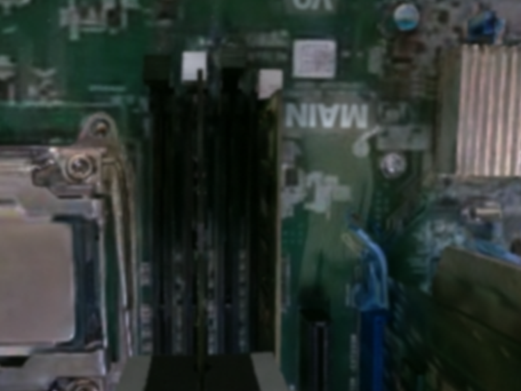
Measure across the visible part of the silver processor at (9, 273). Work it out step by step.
Real size: about 4.6 cm
Edge pixels: (7, 209), (13, 355)
Size in pixels = sqrt((13 - 7)^2 + (355 - 209)^2) = 146 px
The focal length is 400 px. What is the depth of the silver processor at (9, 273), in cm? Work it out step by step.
Distance from the camera = focal length * real size / size in pixels = 400 * 4.6 / 146 = 12.6 cm
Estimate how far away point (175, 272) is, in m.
0.128
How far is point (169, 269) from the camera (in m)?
0.122
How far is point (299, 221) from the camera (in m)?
0.129
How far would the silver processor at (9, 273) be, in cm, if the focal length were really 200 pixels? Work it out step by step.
Distance from the camera = focal length * real size / size in pixels = 200 * 4.6 / 146 = 6.3 cm
